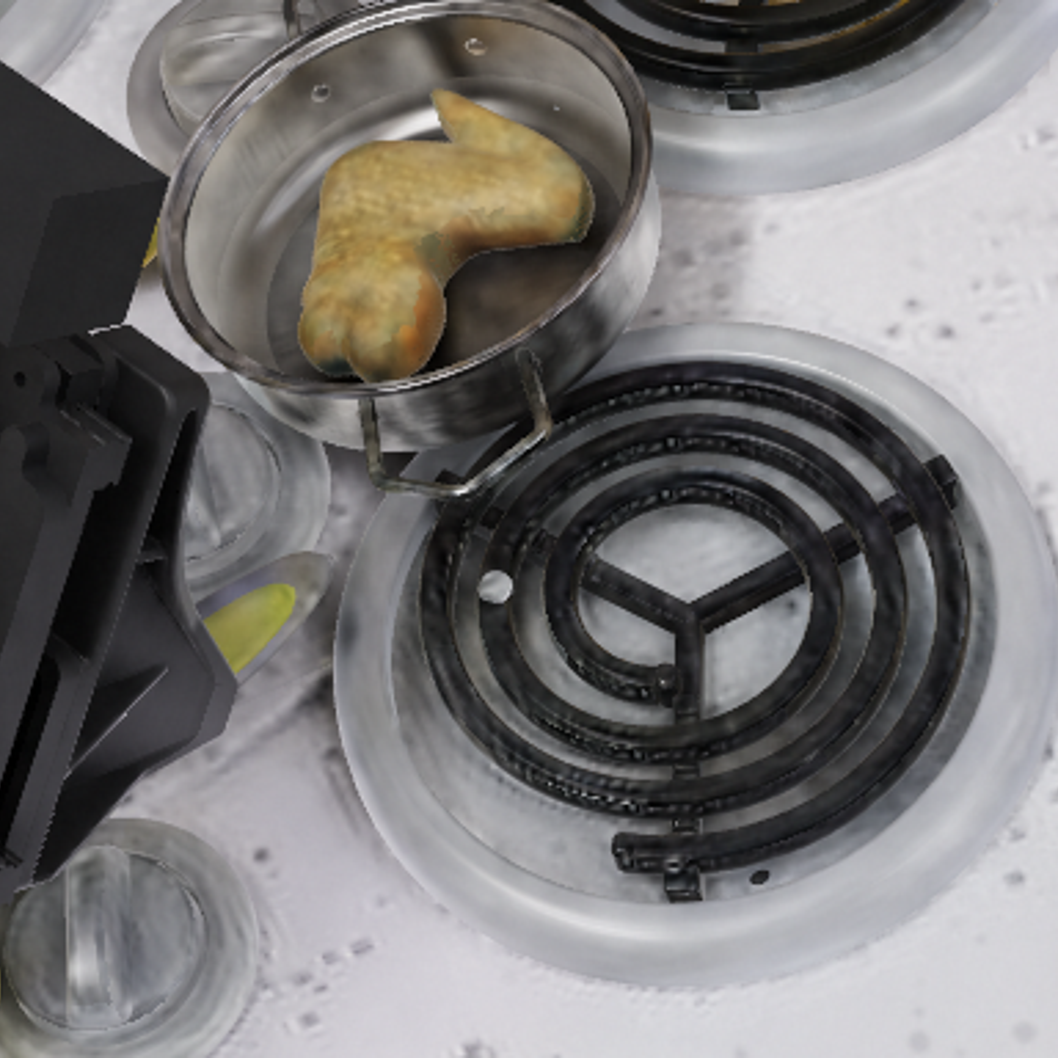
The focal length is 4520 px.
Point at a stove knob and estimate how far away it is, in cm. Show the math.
Location: (117, 946)
Opposite edges: (33, 1020), (175, 877)
Size in the image = sqrt((175 - 33)**2 + (1020 - 877)**2) = 202 px
True size ~ 3.6 cm
Depth = focal length * true size / size in the image = 4520 * 3.6 / 202 = 80.6 cm
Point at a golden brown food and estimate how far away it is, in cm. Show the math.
Location: (392, 257)
Opposite edges: (297, 328), (539, 134)
Size in the image = sqrt((539 - 297)**2 + (328 - 134)**2) = 310 px
True size ~ 6.2 cm
Depth = focal length * true size / size in the image = 4520 * 6.2 / 310 = 90.4 cm
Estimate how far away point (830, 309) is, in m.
0.866
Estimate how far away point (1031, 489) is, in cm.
83.9
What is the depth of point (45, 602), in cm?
71.8
